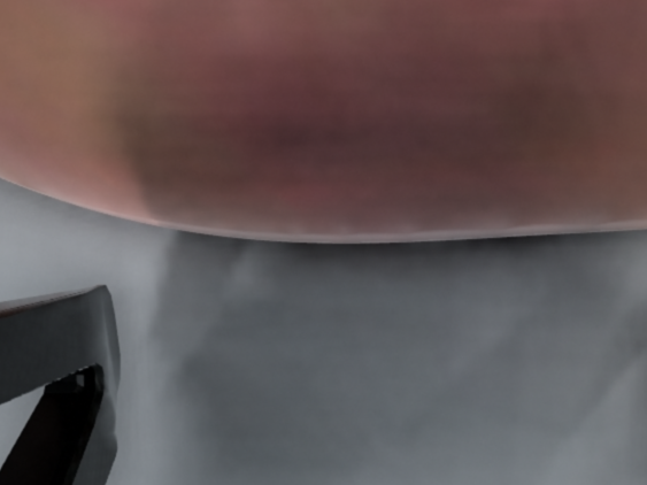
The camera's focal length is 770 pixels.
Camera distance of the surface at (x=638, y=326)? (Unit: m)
0.113

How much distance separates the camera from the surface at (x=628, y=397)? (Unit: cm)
11.2

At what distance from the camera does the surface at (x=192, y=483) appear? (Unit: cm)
11.8

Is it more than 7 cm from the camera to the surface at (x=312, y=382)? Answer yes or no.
Yes

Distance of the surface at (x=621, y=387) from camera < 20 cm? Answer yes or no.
Yes

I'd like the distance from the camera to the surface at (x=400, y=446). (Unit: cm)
11.5

